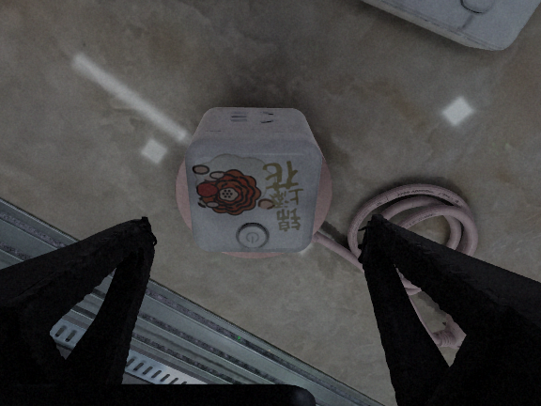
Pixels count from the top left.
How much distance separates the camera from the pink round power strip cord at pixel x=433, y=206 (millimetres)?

It's roughly 243 millimetres from the lens.

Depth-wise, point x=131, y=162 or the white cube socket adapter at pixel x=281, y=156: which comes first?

The white cube socket adapter at pixel x=281, y=156, I think.

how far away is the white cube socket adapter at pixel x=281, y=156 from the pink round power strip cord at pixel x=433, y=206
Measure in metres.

It's about 0.162 metres.

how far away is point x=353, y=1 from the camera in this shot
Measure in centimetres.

Its depth is about 18.1 centimetres.

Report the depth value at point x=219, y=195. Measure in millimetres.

138 millimetres.

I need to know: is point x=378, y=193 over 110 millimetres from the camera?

yes

